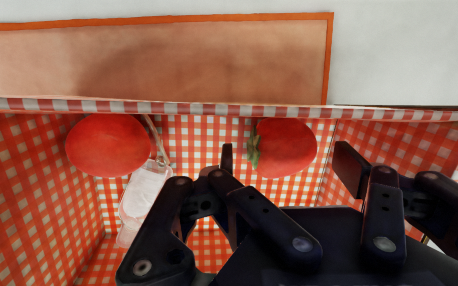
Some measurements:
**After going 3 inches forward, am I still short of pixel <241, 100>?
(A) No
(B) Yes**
A

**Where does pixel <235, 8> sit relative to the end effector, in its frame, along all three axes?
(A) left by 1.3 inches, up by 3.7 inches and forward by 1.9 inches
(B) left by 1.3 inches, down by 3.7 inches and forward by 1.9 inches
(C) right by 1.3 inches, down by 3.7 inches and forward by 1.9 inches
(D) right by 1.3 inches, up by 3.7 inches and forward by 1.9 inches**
A

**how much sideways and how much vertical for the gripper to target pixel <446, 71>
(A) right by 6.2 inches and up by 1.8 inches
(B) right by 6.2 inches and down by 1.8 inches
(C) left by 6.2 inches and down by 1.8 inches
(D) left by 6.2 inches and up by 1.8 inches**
A

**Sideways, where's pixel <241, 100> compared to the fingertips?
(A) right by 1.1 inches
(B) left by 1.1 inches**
B

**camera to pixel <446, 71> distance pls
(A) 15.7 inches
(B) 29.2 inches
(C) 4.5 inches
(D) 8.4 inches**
D

